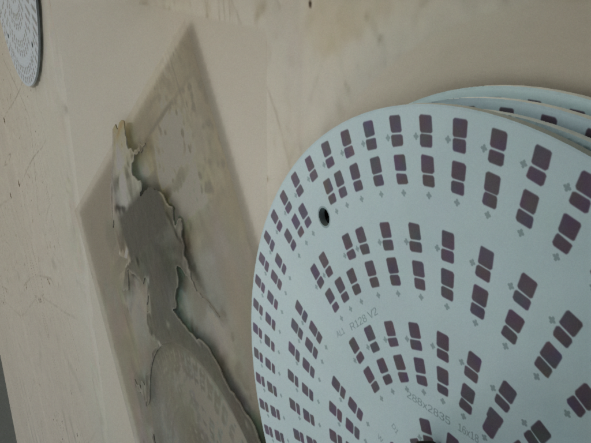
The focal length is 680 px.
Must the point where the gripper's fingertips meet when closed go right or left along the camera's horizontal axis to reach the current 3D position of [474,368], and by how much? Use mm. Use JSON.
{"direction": "right", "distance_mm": 26}

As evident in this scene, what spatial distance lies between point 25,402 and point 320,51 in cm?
83.9

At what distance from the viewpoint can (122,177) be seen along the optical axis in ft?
0.914

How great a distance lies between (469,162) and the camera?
0.285ft

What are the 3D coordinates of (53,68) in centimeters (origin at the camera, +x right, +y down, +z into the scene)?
(-12.7, -8.0, 35.7)

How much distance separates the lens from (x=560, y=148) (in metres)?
0.075

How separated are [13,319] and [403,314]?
0.769m

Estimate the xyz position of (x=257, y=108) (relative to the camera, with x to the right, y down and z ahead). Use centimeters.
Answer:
(-0.9, -2.8, 17.1)

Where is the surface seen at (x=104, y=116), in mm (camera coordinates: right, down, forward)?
(-82, -45, 292)

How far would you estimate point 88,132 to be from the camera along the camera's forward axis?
0.323 meters

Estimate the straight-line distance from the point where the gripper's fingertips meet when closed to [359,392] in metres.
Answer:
0.022

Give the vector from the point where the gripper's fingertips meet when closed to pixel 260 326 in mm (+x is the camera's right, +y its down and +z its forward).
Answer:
(-7, -18, 45)

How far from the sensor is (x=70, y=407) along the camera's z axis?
1.775 ft

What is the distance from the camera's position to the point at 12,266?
688 millimetres

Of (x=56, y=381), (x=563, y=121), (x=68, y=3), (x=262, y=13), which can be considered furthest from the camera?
(x=56, y=381)

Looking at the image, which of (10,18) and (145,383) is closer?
(145,383)

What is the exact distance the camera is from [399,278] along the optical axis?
0.104 metres

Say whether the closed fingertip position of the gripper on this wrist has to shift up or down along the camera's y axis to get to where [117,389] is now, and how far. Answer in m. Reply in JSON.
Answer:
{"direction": "down", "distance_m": 0.052}

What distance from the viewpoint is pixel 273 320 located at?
14.6 cm

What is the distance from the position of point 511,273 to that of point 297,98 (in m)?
0.082

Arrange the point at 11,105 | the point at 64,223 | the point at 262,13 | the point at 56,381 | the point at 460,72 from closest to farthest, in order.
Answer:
the point at 460,72 → the point at 262,13 → the point at 64,223 → the point at 11,105 → the point at 56,381

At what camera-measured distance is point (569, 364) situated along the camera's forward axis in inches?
3.13

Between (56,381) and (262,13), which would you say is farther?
(56,381)

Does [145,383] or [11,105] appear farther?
[11,105]

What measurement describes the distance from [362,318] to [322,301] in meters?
0.013

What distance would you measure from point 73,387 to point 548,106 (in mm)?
492

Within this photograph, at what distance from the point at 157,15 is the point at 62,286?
0.296 meters
